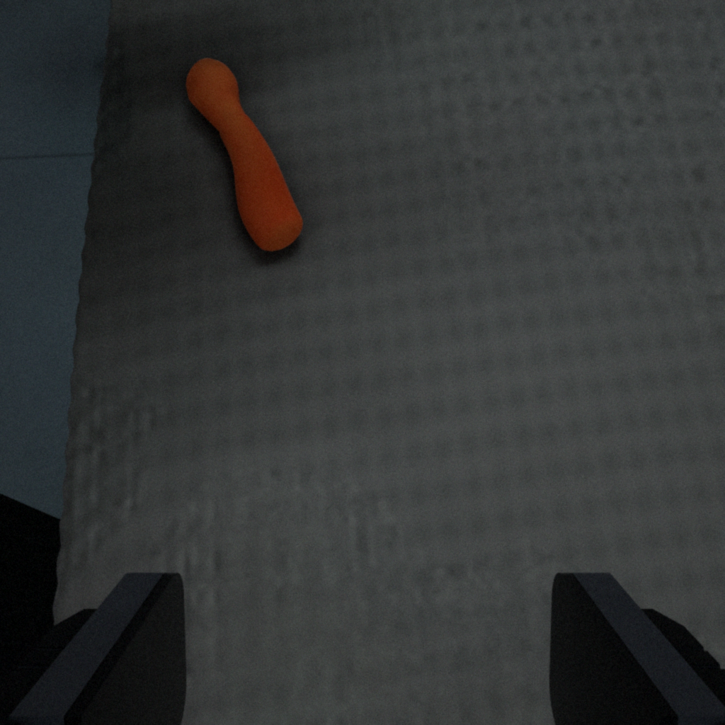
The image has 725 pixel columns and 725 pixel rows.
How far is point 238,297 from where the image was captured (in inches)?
9.13

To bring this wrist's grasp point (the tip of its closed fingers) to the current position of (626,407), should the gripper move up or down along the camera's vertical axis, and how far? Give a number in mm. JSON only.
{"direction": "up", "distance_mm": 26}

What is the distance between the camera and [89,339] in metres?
0.227

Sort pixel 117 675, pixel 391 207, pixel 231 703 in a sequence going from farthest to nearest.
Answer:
1. pixel 391 207
2. pixel 231 703
3. pixel 117 675

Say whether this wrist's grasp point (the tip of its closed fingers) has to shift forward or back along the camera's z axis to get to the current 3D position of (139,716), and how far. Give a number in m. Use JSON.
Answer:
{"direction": "back", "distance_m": 0.017}

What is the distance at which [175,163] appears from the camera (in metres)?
0.249

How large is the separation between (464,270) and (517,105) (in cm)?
6.6

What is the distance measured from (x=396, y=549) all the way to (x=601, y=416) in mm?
70

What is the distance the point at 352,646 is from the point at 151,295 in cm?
11.7

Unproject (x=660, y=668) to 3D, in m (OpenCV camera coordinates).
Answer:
(0.030, 0.031, 0.078)

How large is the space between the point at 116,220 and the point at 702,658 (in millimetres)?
208

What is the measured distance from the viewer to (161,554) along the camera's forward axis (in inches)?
8.08

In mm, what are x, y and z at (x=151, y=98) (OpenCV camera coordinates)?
(-71, -89, 258)

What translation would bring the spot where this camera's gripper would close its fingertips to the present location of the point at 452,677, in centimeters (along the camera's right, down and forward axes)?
(2.2, 4.1, 9.1)

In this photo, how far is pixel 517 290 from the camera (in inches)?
9.18

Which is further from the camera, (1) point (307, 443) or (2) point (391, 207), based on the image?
(2) point (391, 207)

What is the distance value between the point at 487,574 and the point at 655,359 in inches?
3.20

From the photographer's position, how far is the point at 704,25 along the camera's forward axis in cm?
27.0

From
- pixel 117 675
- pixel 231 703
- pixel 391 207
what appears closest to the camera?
pixel 117 675

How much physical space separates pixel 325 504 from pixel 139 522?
0.167 feet

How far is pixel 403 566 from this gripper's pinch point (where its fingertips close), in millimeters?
102

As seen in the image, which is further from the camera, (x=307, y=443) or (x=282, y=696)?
(x=307, y=443)

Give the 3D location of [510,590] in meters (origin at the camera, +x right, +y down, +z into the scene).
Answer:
(0.039, 0.060, 0.202)

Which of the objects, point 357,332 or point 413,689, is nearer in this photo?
point 413,689

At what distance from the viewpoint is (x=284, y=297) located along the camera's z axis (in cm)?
23.2

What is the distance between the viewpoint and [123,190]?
24.5 cm

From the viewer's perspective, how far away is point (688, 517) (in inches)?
8.24
